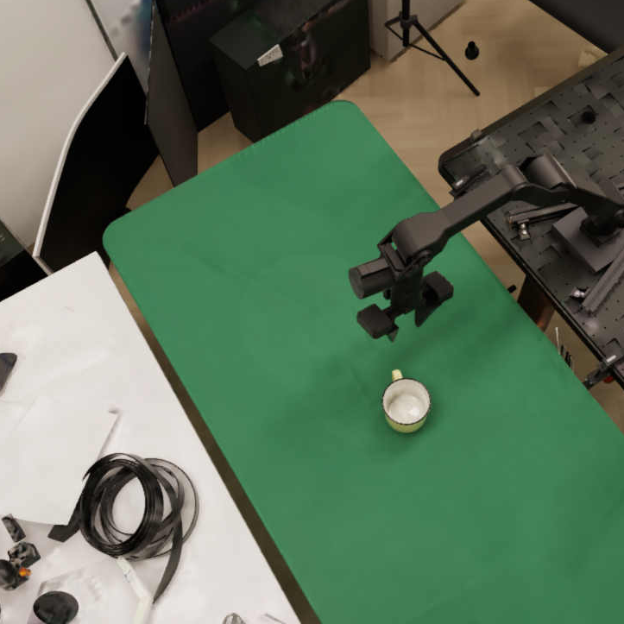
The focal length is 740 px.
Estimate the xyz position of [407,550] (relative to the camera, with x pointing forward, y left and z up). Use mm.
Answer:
(1385, -184, -457)

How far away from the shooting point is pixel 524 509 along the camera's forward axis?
4.560 feet

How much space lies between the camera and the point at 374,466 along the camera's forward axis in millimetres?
1460

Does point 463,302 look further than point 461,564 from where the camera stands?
Yes

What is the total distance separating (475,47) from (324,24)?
114.0 cm

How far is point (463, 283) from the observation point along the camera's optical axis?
5.288ft

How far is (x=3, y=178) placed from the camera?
2.385 metres

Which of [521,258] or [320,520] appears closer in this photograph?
[320,520]

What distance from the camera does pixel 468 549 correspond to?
4.477 feet

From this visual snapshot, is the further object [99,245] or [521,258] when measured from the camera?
[99,245]

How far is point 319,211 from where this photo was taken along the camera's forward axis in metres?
1.725

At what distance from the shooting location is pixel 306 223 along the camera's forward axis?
1716 millimetres

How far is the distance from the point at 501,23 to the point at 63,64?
162.0cm

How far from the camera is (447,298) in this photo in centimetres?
137.7

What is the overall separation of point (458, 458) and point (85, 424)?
2.592ft

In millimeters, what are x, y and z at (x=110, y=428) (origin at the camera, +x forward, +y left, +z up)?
(1567, 428, -248)

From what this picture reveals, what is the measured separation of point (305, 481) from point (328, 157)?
0.779m
